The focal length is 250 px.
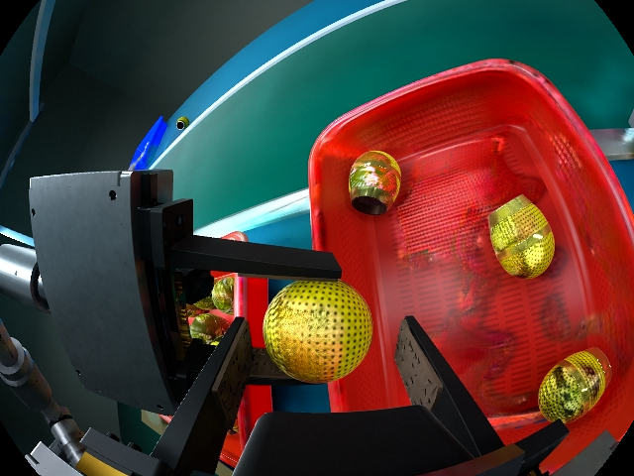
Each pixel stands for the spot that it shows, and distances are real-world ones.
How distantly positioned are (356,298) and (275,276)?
0.037 m

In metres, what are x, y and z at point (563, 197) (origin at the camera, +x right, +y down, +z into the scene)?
(0.232, -0.038, 0.154)

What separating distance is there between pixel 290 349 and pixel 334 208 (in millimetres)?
166

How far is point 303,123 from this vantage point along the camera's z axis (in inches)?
16.58

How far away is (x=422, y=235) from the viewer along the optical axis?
238 millimetres

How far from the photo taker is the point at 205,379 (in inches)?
2.70

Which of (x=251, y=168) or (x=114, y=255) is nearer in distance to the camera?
(x=114, y=255)

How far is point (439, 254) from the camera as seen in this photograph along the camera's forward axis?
0.733 ft

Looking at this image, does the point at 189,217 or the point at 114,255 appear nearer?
the point at 114,255

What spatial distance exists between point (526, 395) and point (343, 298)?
0.210 meters

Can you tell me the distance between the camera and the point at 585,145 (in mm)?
99

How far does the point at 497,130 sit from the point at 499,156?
0.112ft

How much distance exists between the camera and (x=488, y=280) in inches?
7.46

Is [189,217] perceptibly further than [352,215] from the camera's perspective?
No

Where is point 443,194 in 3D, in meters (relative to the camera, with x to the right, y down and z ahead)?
(0.130, -0.044, 0.234)

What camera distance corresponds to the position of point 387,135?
246 mm

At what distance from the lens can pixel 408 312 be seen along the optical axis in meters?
0.226

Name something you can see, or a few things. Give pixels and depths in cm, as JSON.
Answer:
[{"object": "blue tray", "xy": [156, 136], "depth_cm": 116.4}, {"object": "yellow dotted container", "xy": [523, 236], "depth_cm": 13.8}]
